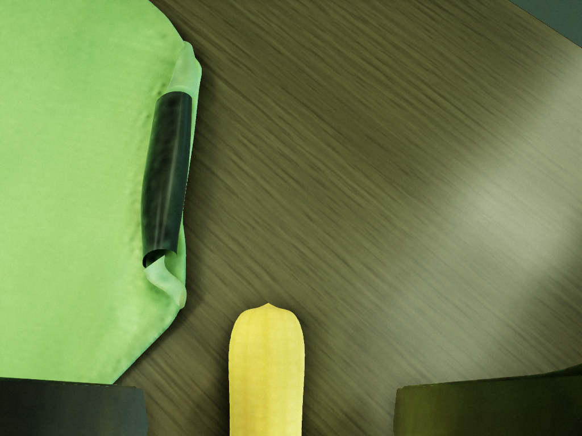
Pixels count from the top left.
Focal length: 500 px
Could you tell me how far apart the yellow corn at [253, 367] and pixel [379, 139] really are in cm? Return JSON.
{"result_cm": 7.5}

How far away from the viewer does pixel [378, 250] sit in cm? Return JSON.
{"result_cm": 13.6}

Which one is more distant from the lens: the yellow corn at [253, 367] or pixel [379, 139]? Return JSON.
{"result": "pixel [379, 139]"}

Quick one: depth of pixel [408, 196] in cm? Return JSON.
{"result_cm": 14.1}

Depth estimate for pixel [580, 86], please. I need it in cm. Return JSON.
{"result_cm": 15.1}

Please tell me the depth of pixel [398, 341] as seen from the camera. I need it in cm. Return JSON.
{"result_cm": 12.9}

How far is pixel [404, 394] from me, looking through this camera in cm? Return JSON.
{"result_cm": 9.9}

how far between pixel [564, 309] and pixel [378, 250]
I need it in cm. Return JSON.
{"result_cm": 5.0}

